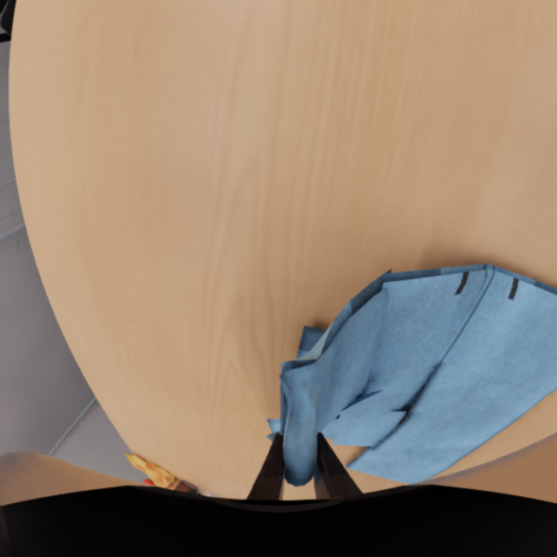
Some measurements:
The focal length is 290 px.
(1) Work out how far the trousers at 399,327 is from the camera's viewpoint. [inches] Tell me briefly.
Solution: About 6.1 in from the camera.
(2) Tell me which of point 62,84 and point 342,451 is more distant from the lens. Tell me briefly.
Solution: Point 342,451 is farther.
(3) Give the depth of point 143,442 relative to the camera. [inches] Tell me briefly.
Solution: The depth is 24.1 in.
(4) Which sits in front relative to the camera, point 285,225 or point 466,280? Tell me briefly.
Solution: That's point 466,280.
